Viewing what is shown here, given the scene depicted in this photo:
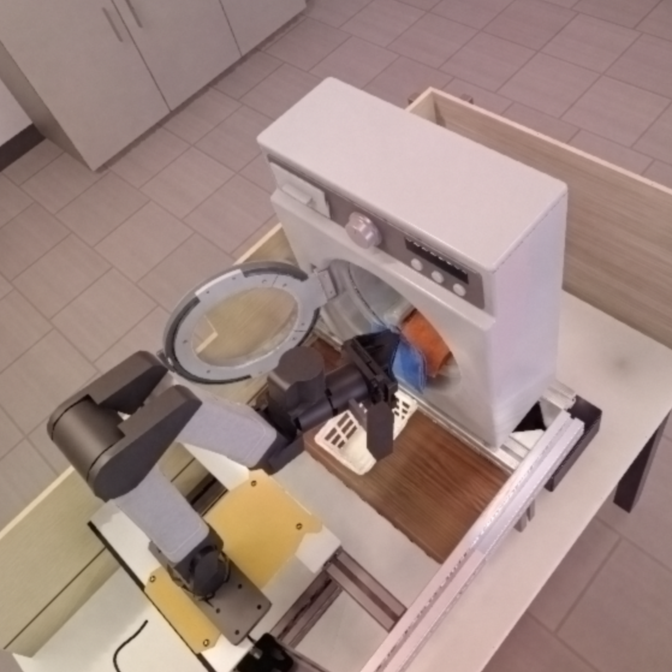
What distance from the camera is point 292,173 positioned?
0.90m

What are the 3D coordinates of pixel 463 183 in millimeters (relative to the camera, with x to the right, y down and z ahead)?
(144, -172, 783)

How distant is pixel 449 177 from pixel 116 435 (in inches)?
17.55

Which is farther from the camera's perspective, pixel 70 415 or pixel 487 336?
pixel 487 336

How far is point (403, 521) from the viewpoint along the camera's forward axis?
3.574ft

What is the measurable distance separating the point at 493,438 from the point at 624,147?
1869mm

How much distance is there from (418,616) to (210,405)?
0.46m

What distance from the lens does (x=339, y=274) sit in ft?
3.57

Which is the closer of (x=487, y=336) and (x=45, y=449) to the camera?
(x=487, y=336)

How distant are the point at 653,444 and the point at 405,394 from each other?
0.67 m

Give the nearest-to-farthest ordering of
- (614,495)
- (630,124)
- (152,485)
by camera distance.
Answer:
(152,485) → (614,495) → (630,124)

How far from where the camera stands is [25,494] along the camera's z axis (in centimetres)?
229.9

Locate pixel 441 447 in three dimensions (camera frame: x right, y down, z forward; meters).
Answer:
(0.169, 0.178, 1.136)

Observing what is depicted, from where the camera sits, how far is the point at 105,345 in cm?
254.8

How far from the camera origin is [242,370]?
1.15 m

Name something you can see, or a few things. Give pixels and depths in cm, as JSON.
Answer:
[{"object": "washing machine soap drawer", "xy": [317, 196], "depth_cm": 87.9}, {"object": "washing machine dial", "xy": [368, 235], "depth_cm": 83.2}, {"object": "washing machine door", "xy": [239, 332], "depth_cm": 108.0}]

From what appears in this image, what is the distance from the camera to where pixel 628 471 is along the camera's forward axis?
5.441 ft

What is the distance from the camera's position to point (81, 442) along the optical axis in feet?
2.23
